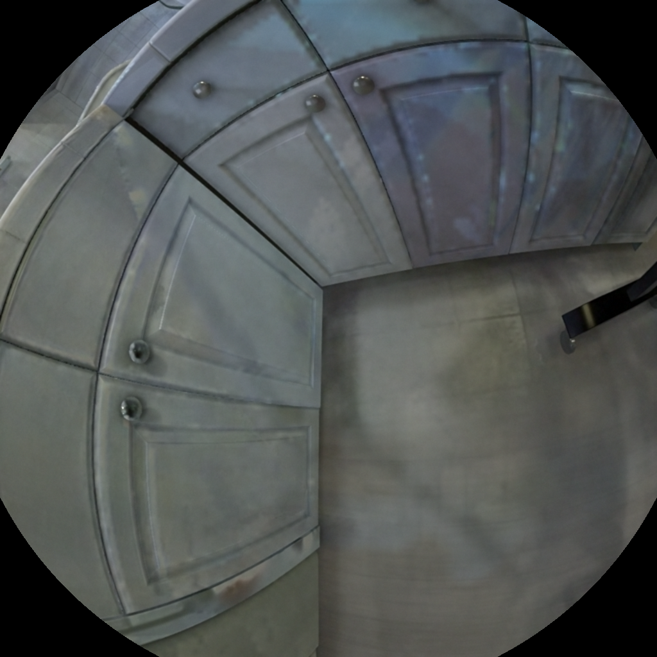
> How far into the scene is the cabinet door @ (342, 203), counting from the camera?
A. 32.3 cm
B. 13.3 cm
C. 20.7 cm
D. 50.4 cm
D
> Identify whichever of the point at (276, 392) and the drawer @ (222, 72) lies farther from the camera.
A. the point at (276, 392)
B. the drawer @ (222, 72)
A
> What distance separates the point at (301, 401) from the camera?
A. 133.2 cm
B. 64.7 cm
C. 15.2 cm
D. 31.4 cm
B
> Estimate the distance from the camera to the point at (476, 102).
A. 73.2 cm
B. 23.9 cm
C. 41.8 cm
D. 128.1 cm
B
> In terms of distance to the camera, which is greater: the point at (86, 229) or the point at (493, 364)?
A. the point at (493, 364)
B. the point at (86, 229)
A
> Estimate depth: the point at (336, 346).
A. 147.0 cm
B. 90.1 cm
B
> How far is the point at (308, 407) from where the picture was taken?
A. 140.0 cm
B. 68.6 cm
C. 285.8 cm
B
